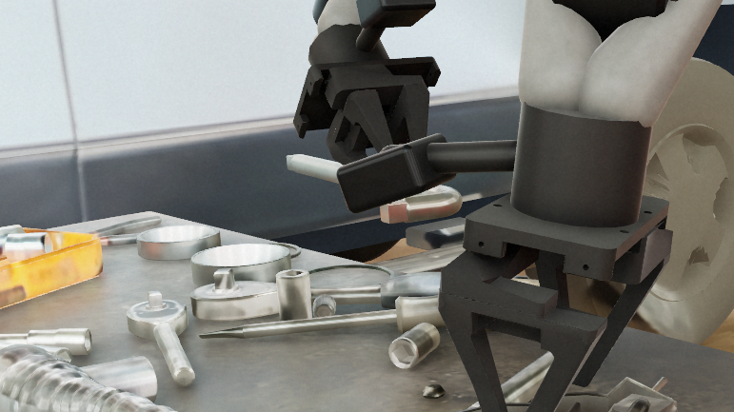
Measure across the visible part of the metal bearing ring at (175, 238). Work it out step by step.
True span ≈ 7.4 cm
Edges: (137, 245), (220, 239)
Span in pixels = √((220 - 137)² + (245 - 239)²) = 83 px
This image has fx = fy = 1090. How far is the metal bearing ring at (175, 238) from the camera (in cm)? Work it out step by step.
Distance from the camera = focal length × true span / span in pixels = 1090 × 7.4 / 83 = 97.2 cm
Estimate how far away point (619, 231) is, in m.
0.453
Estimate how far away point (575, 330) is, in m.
0.422
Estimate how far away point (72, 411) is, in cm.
52.6
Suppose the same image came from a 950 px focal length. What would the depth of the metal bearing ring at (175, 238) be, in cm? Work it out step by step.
Distance from the camera = focal length × true span / span in pixels = 950 × 7.4 / 83 = 84.7 cm
